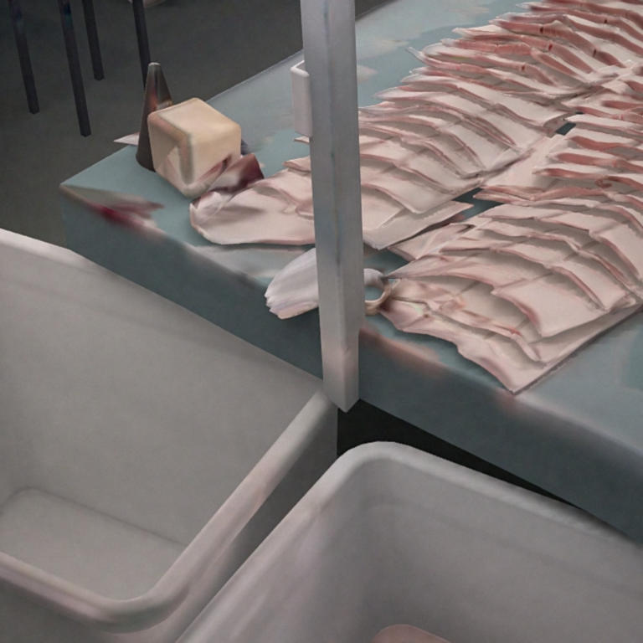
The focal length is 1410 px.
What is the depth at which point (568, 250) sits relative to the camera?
197.8cm

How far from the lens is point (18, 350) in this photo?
102.14 inches

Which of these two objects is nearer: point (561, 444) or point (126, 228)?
point (561, 444)

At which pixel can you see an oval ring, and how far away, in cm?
[374,280], 200.9 cm

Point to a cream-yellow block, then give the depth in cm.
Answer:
(187, 126), 218.8 cm

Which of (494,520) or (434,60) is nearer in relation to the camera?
(494,520)

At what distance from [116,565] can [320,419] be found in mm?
759

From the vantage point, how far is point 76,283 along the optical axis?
7.951 feet

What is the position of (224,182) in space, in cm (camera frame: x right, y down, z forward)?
(-14.8, -21.2, 216.2)

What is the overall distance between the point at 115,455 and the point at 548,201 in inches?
39.46

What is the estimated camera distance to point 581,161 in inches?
84.28

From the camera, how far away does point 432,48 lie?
2474 millimetres

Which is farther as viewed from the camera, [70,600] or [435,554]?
[435,554]

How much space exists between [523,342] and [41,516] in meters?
1.27

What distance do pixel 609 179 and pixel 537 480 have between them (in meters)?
0.48

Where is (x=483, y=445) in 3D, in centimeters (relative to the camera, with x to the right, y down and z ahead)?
(21.7, 16.6, 189.1)

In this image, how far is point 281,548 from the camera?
1853 millimetres

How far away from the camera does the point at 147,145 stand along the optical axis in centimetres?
229.0

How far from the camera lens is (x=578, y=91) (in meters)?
2.35
